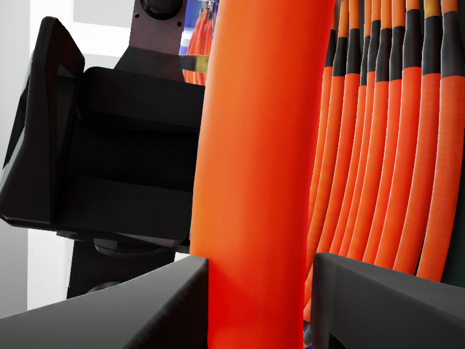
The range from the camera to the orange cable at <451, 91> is 0.378m.
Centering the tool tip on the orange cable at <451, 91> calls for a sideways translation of 0.168m to the right.
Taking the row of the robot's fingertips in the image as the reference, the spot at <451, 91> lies above it.
